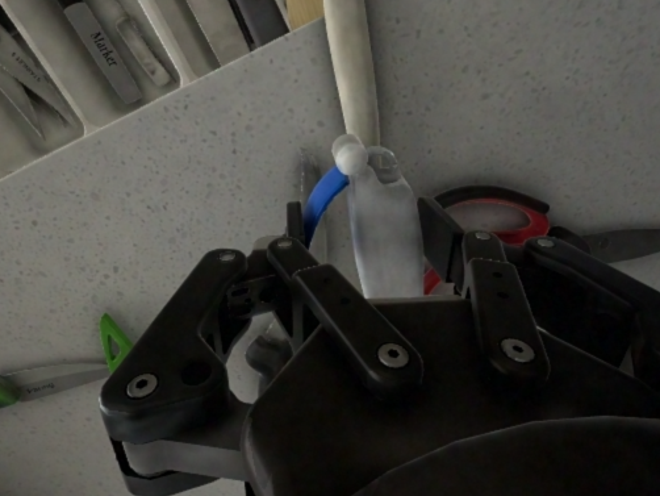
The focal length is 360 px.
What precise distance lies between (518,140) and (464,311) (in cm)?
16.3

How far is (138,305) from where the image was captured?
0.786 ft

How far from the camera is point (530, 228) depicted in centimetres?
24.1

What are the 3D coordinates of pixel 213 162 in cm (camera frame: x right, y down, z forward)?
(-6.8, -5.0, 19.9)

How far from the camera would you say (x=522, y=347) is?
0.079 meters

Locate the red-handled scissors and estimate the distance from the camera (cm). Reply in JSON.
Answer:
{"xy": [605, 248], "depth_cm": 25.4}

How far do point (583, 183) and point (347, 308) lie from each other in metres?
0.222

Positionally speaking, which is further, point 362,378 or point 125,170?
point 125,170

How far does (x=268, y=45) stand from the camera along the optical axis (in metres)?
0.173

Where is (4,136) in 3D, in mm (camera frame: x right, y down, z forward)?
(-295, -102, 297)

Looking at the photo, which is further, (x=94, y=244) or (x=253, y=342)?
(x=253, y=342)

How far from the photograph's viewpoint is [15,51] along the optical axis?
0.845 ft

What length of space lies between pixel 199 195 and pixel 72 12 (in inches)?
8.39

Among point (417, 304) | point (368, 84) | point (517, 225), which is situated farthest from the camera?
point (517, 225)

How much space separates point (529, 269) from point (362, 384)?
3.07 inches

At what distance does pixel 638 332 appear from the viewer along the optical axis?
9.5 cm

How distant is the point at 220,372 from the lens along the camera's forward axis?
0.076 metres

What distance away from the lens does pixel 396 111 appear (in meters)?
0.199
